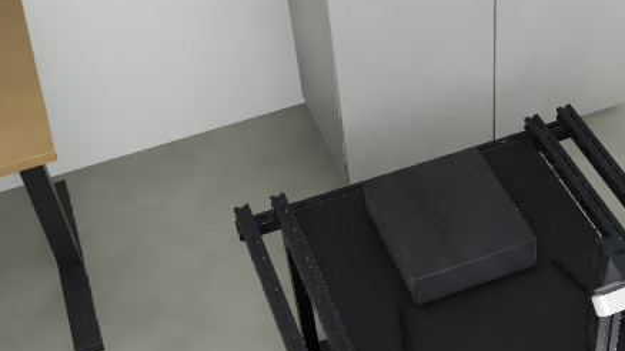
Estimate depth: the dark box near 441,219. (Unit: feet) 6.3 feet
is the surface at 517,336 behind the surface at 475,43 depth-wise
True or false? False
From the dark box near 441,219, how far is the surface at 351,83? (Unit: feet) 3.1 feet
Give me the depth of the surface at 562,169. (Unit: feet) 6.6 feet
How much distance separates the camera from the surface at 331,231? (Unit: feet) 6.6 feet
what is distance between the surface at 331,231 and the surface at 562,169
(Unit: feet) 1.5 feet
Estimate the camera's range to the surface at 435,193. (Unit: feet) 6.4 feet
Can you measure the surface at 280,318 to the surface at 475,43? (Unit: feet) 4.1 feet
